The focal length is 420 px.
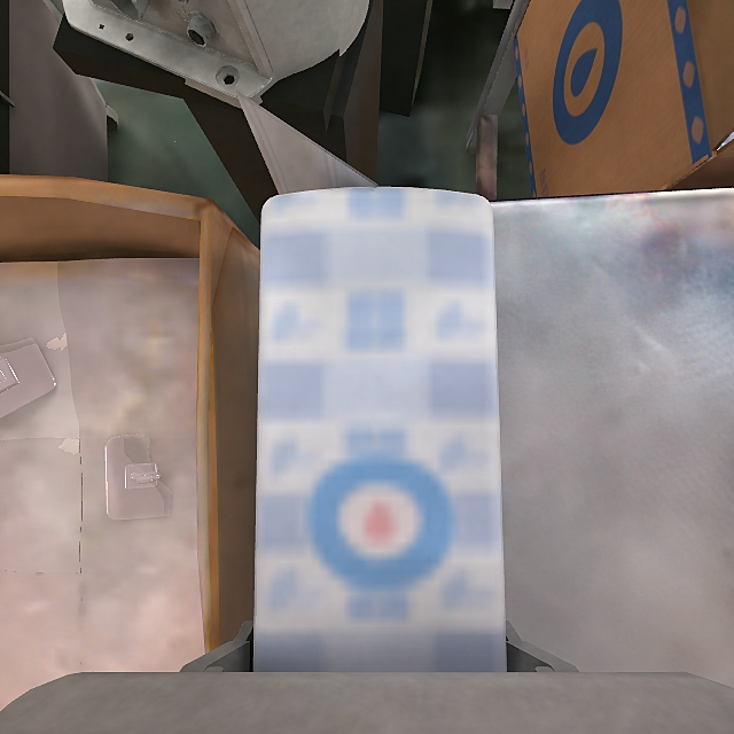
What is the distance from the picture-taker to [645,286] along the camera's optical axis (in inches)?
12.19

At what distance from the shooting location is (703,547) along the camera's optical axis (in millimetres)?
294

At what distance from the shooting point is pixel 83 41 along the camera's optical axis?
0.302m

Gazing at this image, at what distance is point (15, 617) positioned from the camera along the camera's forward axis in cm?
31.6

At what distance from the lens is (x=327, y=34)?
0.947ft

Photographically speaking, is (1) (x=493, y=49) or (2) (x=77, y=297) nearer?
(2) (x=77, y=297)

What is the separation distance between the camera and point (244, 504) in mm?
229

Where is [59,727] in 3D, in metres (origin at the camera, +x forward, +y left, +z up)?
(0.100, 0.074, -0.087)

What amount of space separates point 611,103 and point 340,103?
0.300 meters

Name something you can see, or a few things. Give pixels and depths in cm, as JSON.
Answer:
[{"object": "clear plastic hook", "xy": [142, 499], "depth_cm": 29.1}]

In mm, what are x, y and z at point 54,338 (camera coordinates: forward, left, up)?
(295, 222, 20)

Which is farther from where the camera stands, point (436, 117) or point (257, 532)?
point (436, 117)

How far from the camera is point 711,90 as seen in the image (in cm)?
30.6

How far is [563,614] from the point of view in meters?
0.291

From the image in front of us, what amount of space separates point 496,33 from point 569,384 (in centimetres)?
131.0

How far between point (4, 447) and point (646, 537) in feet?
1.544

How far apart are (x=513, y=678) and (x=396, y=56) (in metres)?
1.170

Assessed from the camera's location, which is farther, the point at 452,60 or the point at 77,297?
the point at 452,60
